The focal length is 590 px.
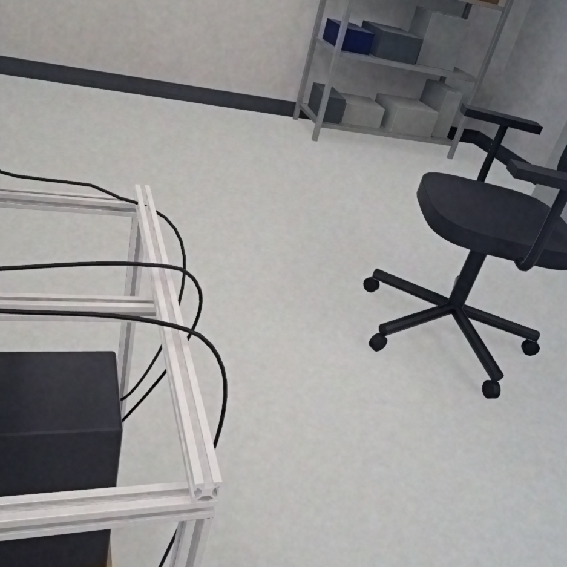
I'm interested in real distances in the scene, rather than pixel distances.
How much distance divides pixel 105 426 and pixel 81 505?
351 millimetres

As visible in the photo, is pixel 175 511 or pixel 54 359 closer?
pixel 175 511

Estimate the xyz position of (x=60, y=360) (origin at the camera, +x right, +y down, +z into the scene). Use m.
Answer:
(-0.311, 0.108, 0.822)

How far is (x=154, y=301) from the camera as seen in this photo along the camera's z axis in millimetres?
603

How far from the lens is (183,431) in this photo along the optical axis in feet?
1.472

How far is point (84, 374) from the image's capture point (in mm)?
809

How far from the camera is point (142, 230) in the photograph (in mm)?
723

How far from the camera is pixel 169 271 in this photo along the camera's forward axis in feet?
2.072

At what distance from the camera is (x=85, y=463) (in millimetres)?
755

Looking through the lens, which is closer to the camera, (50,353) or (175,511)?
(175,511)

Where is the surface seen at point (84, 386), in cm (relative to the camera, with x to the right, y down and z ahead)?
(-26.7, 13.8, 79.1)

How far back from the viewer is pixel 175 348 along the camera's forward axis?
525mm

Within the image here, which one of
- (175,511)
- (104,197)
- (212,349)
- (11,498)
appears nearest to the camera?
(11,498)

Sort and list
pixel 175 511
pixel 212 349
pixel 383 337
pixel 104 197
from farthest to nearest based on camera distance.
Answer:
pixel 383 337 > pixel 104 197 > pixel 212 349 > pixel 175 511

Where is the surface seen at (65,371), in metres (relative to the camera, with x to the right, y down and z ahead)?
(-0.298, 0.120, 0.807)

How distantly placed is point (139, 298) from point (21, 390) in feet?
0.881

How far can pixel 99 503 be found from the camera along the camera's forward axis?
40.6 centimetres

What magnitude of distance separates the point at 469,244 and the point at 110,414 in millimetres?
1155

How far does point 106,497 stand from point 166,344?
0.155 m

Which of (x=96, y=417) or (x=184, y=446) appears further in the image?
(x=96, y=417)

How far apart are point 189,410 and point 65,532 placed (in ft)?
0.406

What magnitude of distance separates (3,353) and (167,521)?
1.634 feet

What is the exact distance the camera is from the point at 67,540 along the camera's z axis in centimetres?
82.7
